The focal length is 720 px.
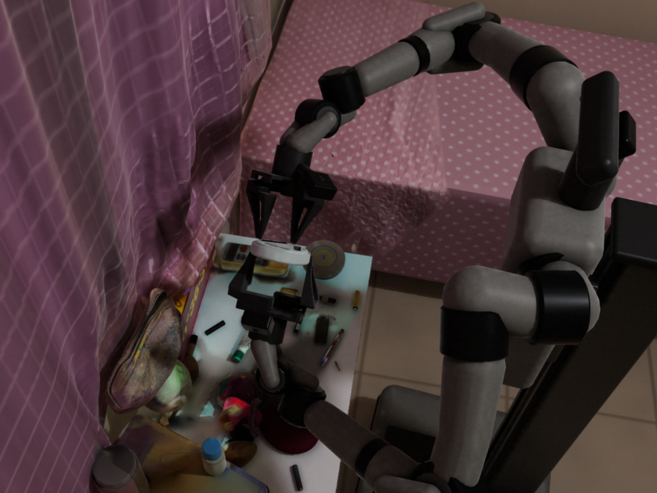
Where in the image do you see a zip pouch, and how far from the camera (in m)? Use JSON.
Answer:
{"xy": [137, 382], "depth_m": 1.159}

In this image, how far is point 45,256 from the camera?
0.833 m

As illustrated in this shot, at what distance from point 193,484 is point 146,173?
51.5cm

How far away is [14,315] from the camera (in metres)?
0.769

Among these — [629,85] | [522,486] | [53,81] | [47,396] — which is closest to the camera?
[53,81]

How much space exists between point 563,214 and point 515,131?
1.162 metres

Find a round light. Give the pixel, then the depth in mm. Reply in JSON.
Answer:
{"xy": [301, 253], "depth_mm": 1088}

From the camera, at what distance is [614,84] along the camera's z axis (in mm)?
907

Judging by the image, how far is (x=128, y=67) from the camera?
3.362 feet

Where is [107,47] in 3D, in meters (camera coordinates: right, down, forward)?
(-0.288, -0.260, 0.944)

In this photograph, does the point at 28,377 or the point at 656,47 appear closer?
the point at 28,377

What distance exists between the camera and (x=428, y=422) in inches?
75.44

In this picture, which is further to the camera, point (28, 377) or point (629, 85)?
point (629, 85)

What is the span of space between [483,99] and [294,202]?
1165mm

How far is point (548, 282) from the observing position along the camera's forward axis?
2.942 ft

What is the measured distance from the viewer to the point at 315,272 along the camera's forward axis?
1.504m

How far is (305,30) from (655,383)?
1.553m

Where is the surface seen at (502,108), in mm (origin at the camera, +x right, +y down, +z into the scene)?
(511, -406, 2125)

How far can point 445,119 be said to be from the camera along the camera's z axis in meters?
2.074
